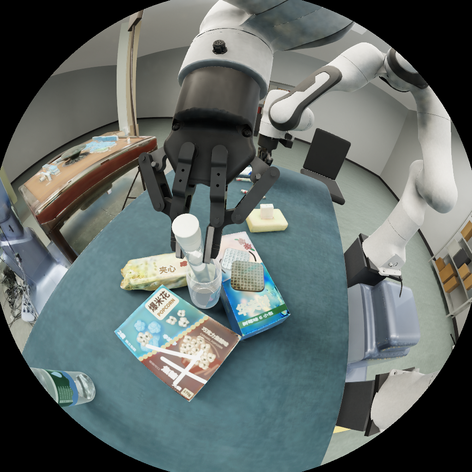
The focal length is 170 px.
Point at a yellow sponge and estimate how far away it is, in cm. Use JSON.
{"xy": [255, 224], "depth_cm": 44.2}
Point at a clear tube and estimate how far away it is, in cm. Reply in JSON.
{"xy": [192, 250], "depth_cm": 13.3}
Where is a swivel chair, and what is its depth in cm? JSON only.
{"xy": [334, 153], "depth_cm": 136.5}
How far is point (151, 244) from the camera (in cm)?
38.6
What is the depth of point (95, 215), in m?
1.386
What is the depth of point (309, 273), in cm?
39.4
